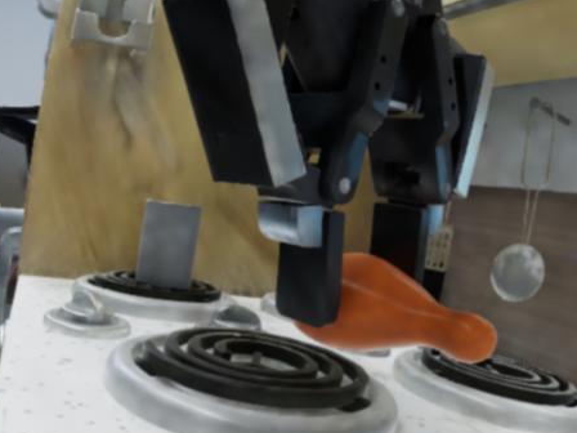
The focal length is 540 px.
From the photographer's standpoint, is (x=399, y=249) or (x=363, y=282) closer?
(x=363, y=282)

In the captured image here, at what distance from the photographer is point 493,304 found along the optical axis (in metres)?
0.455

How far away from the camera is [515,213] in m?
0.452

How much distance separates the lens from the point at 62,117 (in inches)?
17.77

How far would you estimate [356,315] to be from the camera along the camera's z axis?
0.534 feet

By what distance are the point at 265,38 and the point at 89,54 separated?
1.255ft

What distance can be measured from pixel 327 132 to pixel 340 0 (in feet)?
0.136

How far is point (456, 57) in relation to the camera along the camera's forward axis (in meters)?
0.203

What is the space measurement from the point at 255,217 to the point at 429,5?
0.369 metres

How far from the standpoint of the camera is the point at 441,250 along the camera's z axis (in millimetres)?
448

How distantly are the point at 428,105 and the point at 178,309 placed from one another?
0.242m

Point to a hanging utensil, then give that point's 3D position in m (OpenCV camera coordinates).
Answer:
(506, 277), at (0.161, 0.039, 0.376)

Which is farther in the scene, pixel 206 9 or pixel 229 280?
pixel 229 280

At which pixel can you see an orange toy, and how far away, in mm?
[380, 315], 161 mm

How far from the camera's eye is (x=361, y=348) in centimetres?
17.0

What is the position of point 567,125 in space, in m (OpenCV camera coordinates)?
(0.216, -0.078, 0.384)

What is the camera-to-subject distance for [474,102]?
208 millimetres

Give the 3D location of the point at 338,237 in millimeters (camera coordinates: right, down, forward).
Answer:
(15, 6, 160)

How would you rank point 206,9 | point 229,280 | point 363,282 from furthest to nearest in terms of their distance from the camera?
1. point 229,280
2. point 363,282
3. point 206,9
